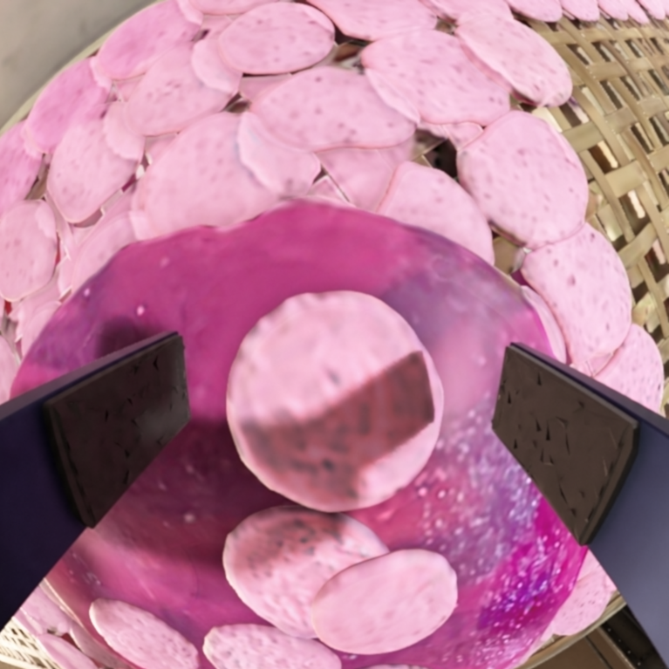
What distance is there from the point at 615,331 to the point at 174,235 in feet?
0.736

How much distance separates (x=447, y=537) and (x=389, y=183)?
6.19 inches

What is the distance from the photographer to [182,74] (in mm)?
141

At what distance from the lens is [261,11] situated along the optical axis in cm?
13.6

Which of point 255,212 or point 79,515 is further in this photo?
point 255,212

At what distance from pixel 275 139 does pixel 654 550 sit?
18.3cm

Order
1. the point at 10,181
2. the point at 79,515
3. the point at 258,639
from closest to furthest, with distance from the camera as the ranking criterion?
the point at 79,515 < the point at 258,639 < the point at 10,181

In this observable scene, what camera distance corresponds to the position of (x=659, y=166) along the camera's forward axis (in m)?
0.149

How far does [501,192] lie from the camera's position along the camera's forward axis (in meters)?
0.140

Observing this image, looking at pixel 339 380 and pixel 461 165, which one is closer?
pixel 339 380

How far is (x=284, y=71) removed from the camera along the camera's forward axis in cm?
14.0

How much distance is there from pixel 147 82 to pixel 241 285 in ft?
0.491

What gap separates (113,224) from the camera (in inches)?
5.76

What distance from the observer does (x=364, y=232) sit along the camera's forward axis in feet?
0.441

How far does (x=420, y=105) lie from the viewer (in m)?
0.140

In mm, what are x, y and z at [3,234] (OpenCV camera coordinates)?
(-227, -69, 149)

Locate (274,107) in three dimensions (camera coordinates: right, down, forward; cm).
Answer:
(-3.0, -11.2, 14.2)
